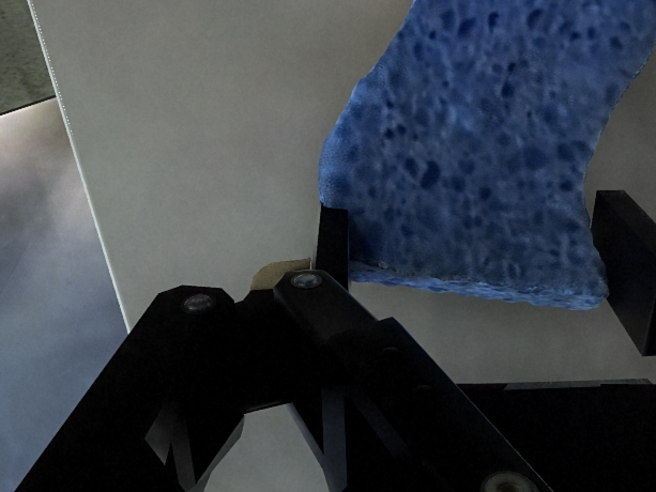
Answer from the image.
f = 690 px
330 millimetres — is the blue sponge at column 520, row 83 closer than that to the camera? Yes
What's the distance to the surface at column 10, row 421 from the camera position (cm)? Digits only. 37.0
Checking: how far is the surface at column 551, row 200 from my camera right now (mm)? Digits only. 156
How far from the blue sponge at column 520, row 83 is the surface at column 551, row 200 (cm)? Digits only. 3.0
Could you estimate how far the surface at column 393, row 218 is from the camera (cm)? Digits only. 15.5
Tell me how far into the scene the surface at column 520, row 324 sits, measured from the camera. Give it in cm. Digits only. 20.6
